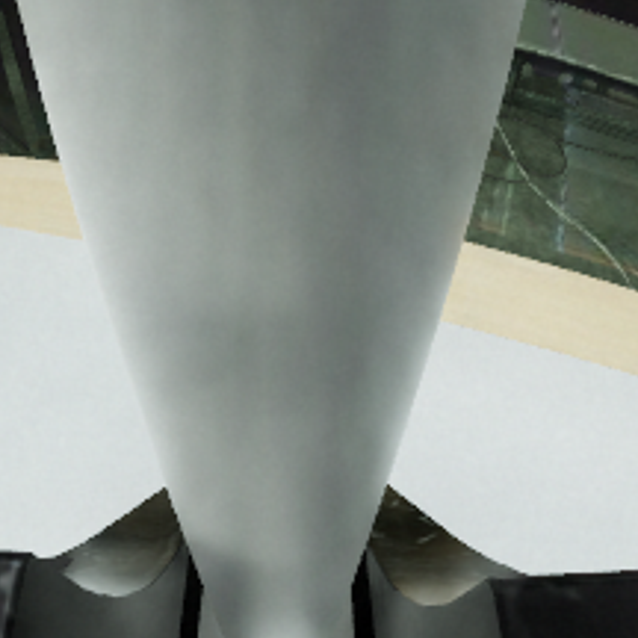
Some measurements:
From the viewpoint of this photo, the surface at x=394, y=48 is 0.020 meters away.
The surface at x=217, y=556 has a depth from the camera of 0.058 meters.
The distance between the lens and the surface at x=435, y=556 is 0.078 meters.
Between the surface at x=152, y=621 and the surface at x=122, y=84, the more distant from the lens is the surface at x=152, y=621.
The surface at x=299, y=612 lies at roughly 0.071 meters from the camera.
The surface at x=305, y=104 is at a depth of 0.021 meters.
